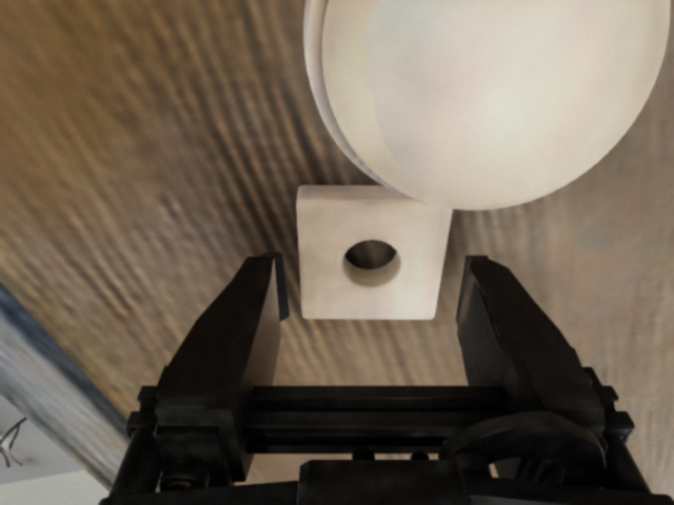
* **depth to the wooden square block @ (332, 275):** 144mm
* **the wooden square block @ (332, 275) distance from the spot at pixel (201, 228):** 42mm
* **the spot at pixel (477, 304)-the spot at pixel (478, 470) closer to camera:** The spot at pixel (478, 470)
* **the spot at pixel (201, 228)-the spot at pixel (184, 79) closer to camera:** The spot at pixel (184, 79)
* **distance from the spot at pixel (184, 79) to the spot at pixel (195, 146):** 18mm
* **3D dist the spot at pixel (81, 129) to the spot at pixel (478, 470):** 125mm
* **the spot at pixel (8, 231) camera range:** 148mm
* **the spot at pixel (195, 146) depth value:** 131mm
